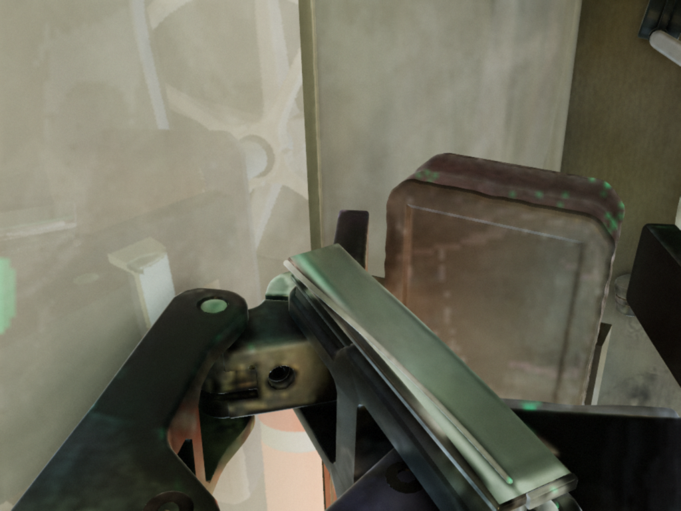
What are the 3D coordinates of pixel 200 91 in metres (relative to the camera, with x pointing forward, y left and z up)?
(0.124, 0.026, 0.031)

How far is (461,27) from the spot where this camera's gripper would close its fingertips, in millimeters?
171

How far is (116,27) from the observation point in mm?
101

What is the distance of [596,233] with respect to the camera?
0.134 m

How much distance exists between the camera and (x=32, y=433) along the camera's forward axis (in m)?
0.098

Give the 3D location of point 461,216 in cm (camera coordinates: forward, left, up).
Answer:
(14.7, -2.7, 0.9)

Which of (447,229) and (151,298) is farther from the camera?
(447,229)

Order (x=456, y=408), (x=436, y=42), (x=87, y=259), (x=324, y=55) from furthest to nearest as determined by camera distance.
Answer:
(x=436, y=42), (x=324, y=55), (x=87, y=259), (x=456, y=408)

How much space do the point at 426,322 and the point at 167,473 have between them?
9.5 centimetres

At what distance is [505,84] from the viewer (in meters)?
0.441

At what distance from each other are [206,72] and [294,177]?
0.047m

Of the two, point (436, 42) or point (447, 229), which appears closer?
point (447, 229)

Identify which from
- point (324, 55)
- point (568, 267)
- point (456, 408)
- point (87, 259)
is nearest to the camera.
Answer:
point (456, 408)

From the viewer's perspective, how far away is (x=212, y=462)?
113 millimetres

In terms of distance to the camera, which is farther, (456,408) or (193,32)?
(193,32)

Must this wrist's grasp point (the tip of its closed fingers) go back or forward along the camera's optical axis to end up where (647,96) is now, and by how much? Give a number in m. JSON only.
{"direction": "forward", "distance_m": 0.789}

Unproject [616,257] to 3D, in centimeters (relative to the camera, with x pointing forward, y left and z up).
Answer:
(107.2, -45.2, -0.4)

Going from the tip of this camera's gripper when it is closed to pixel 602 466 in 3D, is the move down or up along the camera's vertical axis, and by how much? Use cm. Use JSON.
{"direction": "down", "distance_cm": 3.1}

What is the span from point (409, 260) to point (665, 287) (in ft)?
0.184

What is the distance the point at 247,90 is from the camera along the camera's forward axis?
14.0cm

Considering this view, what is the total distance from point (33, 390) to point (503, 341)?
0.103m

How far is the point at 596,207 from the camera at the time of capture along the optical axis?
0.138 metres

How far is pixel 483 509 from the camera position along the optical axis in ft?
0.230

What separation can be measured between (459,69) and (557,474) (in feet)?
0.883

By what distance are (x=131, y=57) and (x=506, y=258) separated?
8.8 centimetres

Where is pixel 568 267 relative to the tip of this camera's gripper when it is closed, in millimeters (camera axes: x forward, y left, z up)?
(-26, -9, -6)

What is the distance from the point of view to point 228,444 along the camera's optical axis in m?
0.116
